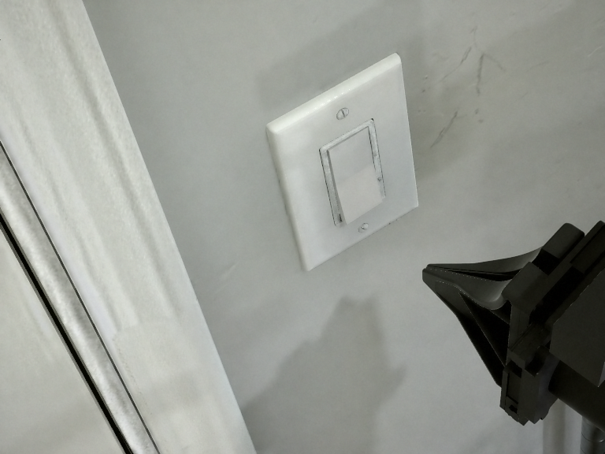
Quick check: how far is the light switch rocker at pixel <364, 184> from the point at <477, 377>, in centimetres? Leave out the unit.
29.5
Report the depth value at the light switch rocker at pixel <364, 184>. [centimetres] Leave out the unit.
68.6
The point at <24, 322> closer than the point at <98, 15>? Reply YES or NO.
NO
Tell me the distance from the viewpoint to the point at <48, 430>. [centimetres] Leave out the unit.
70.5
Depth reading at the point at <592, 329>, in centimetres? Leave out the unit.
50.0
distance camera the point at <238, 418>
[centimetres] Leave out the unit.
76.0
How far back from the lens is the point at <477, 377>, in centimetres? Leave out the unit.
92.9
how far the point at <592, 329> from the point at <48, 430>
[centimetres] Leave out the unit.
33.9
